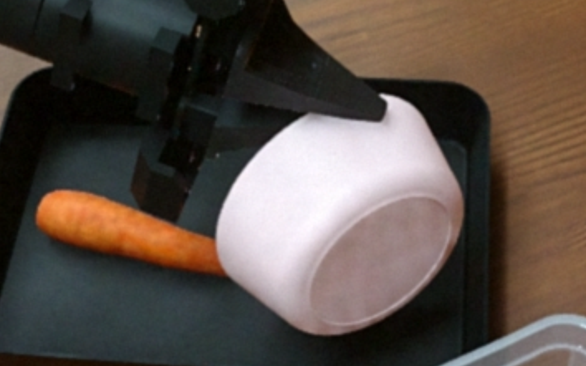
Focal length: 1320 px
The distance from the camera to the spot at (265, 93) comes out to 564 mm.
Of the orange carrot at pixel (83, 224) and the pink bowl at pixel (361, 192), the more distant from the viewpoint is the orange carrot.
The camera depth at the spot at (138, 345) is 688 mm.
From the viewpoint of this photo, the spot at (336, 33) is 816 mm away.
The camera is separated from the spot at (81, 50) by 570 mm.
A string stretched from the orange carrot at pixel (83, 224) to the pink bowl at pixel (361, 192) would measure 198 mm.
Of the spot at (361, 125) and the spot at (176, 298), the one in front from the camera's view is the spot at (361, 125).
The depth of the spot at (538, 245) is 716 mm.
